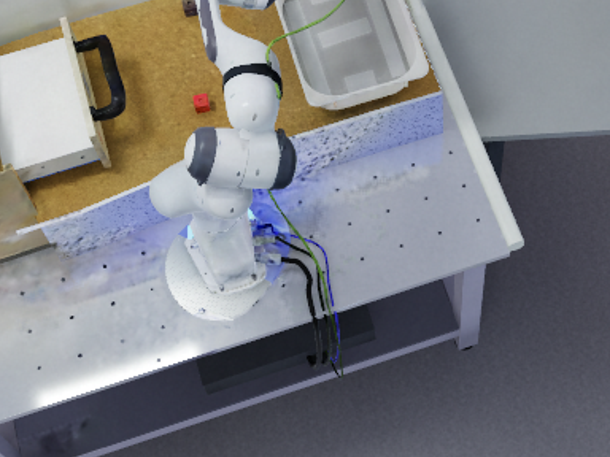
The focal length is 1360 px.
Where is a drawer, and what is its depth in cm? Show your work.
Pixel: (24, 83)
Opposite edges: (44, 42), (72, 168)
Apparent span = √((72 - 44)² + (168 - 42)²) = 129 px
Actual span ≈ 31.2 cm
Depth = focal length · actual span / apparent span = 1360 · 31.2 / 129 = 328.9 cm
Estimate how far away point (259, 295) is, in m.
3.16
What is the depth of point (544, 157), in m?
4.21
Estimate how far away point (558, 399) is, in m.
3.85
